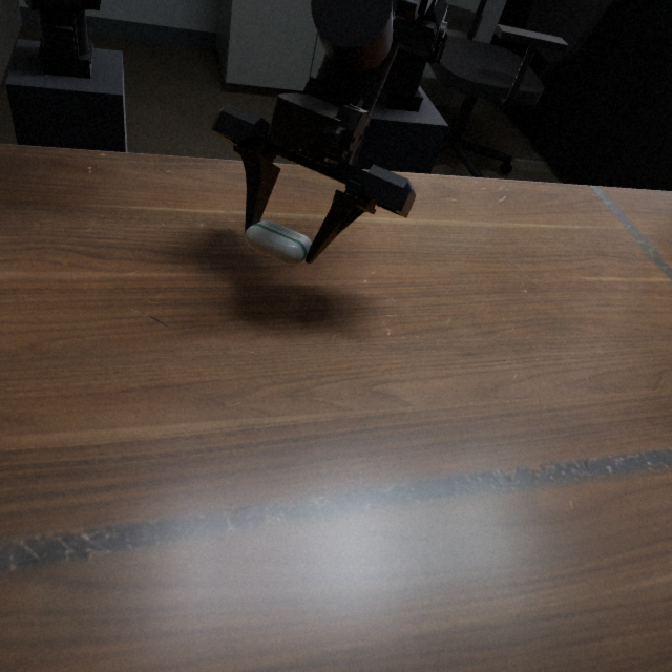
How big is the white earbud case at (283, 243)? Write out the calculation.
True size ≈ 5.9 cm
Endpoints: (247, 228), (307, 254)
Apparent size = √((307 - 247)² + (254 - 228)²) = 65 px
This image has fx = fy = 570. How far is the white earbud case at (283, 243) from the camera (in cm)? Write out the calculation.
Depth = focal length × true size / apparent size = 570 × 5.9 / 65 = 51.7 cm
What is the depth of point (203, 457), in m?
0.426
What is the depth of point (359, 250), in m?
0.643
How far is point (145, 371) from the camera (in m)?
0.467
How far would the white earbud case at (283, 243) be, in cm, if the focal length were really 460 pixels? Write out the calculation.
Depth = focal length × true size / apparent size = 460 × 5.9 / 65 = 41.8 cm
